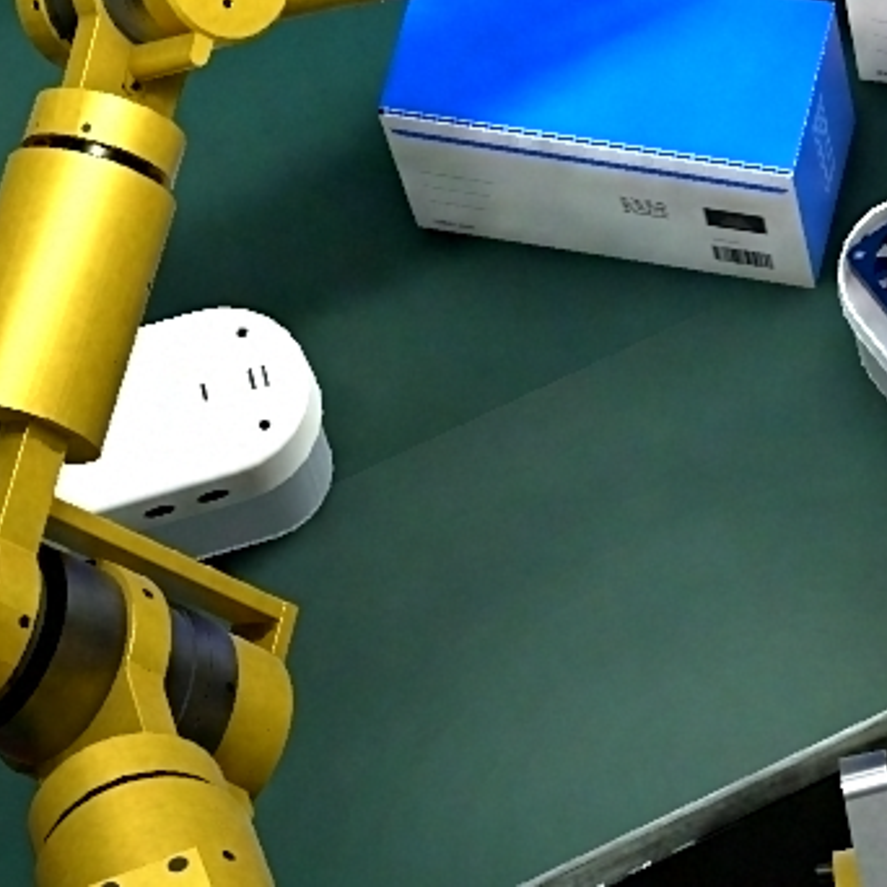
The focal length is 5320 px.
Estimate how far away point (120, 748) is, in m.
1.921
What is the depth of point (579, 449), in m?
2.365
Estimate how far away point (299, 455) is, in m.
2.301
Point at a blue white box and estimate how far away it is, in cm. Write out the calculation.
Location: (592, 84)
Opposite edges: (389, 77), (847, 149)
Size in the image = √((847 − 389)² + (149 − 77)²) = 464 px
Real size ≈ 21.0 cm
Distance from the camera = focal length × real size ÷ size in the image = 5320 × 21.0 ÷ 464 = 240.8 cm
